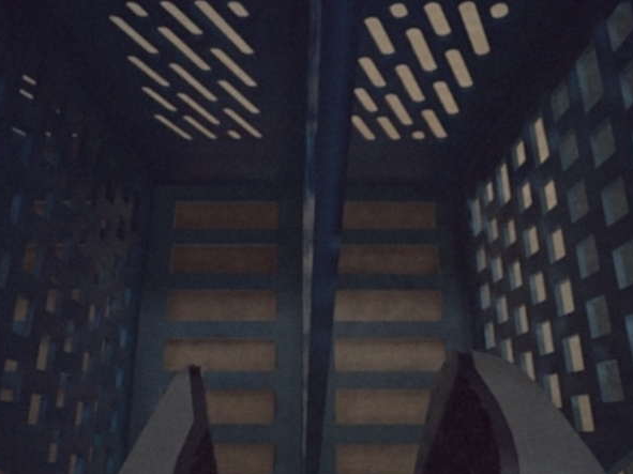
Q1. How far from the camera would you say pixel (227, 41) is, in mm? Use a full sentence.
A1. The camera is separated from pixel (227, 41) by 192 millimeters.

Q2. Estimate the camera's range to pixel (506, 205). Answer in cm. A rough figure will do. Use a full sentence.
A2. The distance from the camera to pixel (506, 205) is 24 centimeters.

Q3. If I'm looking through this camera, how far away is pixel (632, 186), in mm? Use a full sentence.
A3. Looking through the camera, pixel (632, 186) is about 148 millimeters away.

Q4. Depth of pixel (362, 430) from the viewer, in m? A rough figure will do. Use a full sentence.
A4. Pixel (362, 430) sits 0.26 meters from the camera.

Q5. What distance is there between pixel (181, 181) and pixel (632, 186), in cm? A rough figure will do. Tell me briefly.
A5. Straight-line distance, pixel (181, 181) to pixel (632, 186): 21 centimeters.

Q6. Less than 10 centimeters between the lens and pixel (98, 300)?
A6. No.

